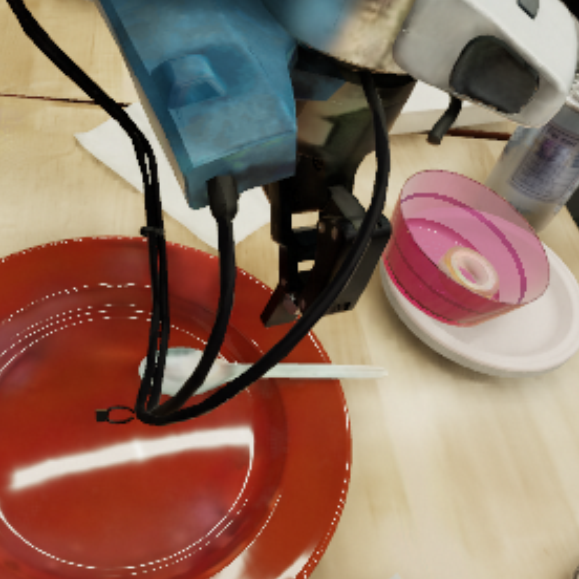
Operator: Which of the white spoon at (334,370) and the pink bowl at (458,217) is at the front, depth-wise?
Robot: the white spoon
Operator: For this image, determine the depth of the spot at pixel (59,435). Report lengths in centimeters.
Robot: 35.6 cm
Operator: The pink bowl at (458,217) from the spot at pixel (187,416), distance? Report lengths in centimeters.
Robot: 35.1 cm
Operator: Guess how far the spot at pixel (72,431) is from the lens. Report lengths in centimeters.
Robot: 35.9 cm
Operator: At what distance from the camera does the spot at pixel (540,460) appear? Report lengths in centimeters.
Robot: 42.7 cm
